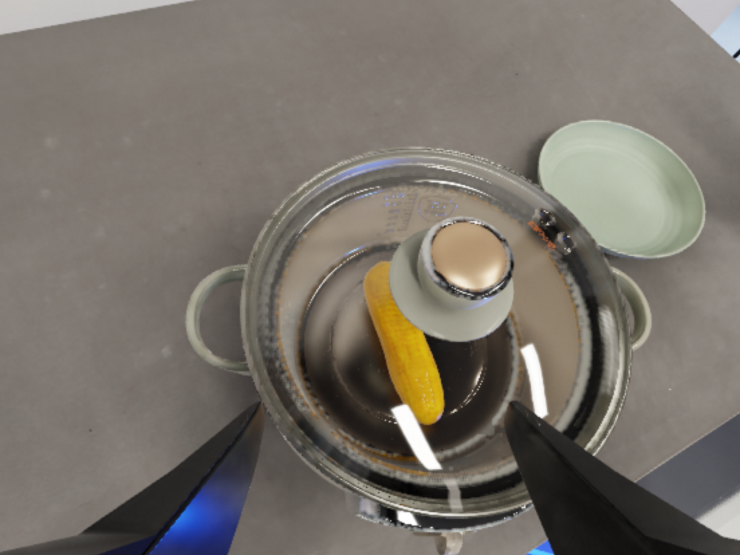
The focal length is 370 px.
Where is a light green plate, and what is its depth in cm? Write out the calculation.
Position in the image: (607, 184)
Edge pixels: (565, 126), (683, 249)
Apparent size = sqrt((683 - 565)^2 + (249 - 126)^2) = 170 px
True size: about 19.7 cm
Distance from the camera = focal length * true size / apparent size = 370 * 19.7 / 170 = 42.9 cm
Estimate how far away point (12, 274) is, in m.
0.35
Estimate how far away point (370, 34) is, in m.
0.52
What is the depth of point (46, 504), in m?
0.28
